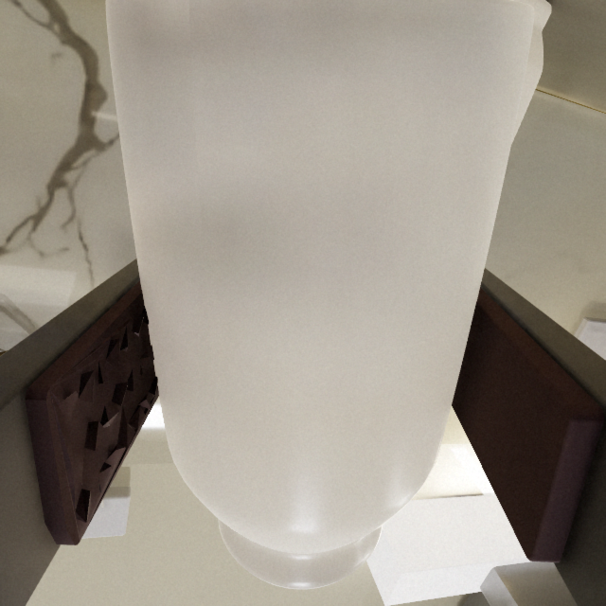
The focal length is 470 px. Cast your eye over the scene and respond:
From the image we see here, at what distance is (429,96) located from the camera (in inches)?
1.72

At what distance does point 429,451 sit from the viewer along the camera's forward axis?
0.074 meters

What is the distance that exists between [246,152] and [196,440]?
4.3 cm

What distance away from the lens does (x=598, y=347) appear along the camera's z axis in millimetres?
873

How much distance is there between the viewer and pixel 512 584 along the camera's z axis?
2.900ft

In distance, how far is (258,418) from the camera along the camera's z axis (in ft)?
0.199

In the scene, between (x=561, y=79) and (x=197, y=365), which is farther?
(x=561, y=79)

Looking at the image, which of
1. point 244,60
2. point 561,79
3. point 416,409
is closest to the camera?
point 244,60

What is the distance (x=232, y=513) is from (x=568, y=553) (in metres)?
0.046

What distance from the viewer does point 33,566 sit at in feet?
0.151

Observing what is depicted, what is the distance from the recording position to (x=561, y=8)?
0.243 metres

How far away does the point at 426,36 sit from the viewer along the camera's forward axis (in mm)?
41

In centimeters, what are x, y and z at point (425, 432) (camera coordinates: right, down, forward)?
(1.8, 1.9, 6.9)

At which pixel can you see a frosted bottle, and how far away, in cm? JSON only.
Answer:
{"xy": [261, 270], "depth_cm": 5.0}

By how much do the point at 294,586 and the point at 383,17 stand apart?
3.70 inches

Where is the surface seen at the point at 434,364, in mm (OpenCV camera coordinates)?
(17, 8, 62)

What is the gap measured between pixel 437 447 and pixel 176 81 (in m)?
0.065

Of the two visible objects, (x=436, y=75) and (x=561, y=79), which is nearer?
(x=436, y=75)
